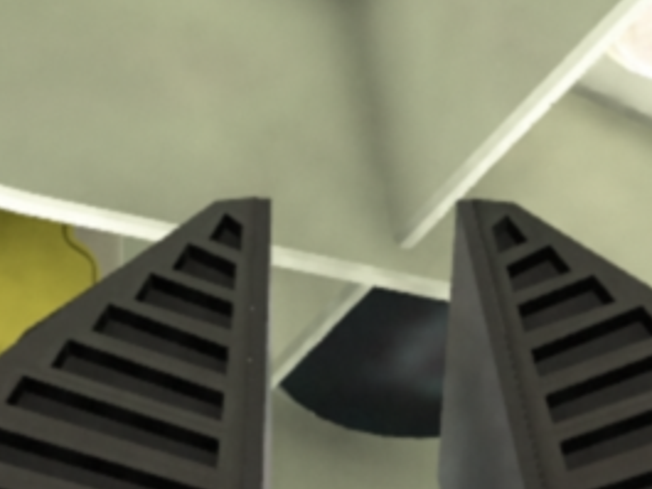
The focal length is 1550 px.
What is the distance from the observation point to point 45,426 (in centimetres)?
9.4

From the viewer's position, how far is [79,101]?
0.528 ft

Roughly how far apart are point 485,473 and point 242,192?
6.9 centimetres

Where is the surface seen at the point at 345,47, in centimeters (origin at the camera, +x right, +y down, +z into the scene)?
(0.2, -2.5, 19.7)

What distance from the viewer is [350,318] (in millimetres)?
236

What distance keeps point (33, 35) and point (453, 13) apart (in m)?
0.050

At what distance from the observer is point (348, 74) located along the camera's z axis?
0.193m

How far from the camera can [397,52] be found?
0.190 metres

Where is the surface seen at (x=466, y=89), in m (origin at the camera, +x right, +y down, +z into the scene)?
(0.016, -0.017, 0.174)

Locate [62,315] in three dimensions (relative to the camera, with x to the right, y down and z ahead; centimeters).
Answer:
(-1.8, 0.5, 10.4)

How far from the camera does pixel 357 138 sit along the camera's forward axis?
186 mm

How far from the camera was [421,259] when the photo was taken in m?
0.178

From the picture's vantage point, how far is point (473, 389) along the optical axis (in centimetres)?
11.0

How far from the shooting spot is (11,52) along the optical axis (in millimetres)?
159
